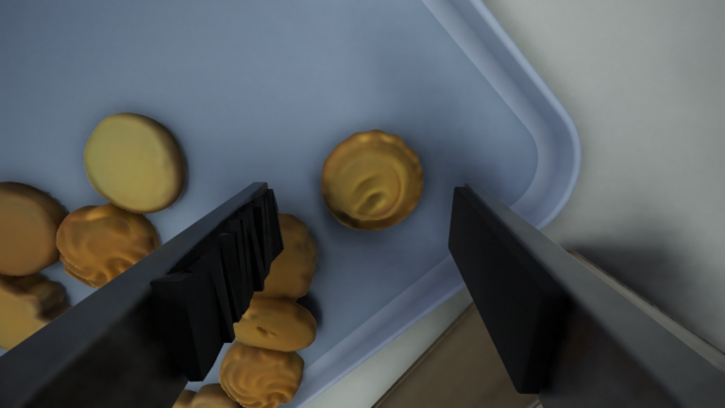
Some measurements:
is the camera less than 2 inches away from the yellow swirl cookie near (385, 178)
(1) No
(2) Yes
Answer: (1)
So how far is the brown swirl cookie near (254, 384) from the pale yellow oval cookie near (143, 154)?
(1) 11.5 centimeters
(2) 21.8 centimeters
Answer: (1)
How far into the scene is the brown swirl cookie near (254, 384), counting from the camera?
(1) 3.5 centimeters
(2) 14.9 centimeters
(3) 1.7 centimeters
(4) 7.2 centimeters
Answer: (2)
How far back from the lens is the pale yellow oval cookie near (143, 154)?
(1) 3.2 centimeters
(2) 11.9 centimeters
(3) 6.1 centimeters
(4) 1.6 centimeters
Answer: (2)
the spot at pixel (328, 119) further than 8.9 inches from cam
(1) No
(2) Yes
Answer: (1)
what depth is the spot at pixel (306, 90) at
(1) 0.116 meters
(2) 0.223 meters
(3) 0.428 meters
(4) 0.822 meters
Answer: (1)
